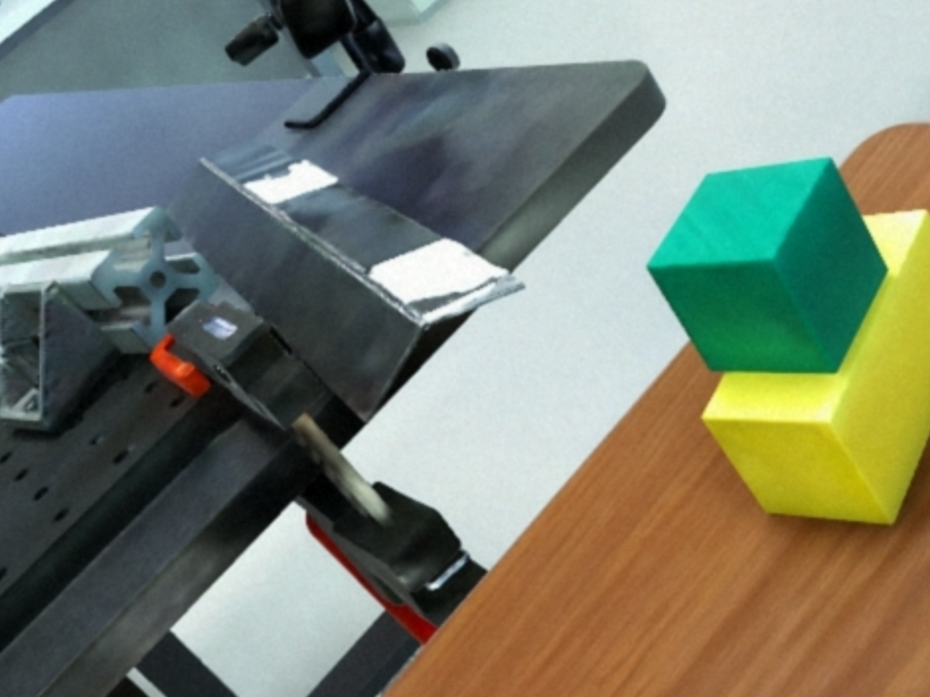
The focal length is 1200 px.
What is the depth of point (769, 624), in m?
0.23
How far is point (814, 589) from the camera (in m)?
0.23
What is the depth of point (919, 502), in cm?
23.1
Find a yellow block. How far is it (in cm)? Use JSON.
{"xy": [798, 427], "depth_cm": 22.4}
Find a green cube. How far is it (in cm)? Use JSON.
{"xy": [778, 261], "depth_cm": 21.5}
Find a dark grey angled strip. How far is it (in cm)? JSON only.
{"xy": [275, 216], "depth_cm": 46.7}
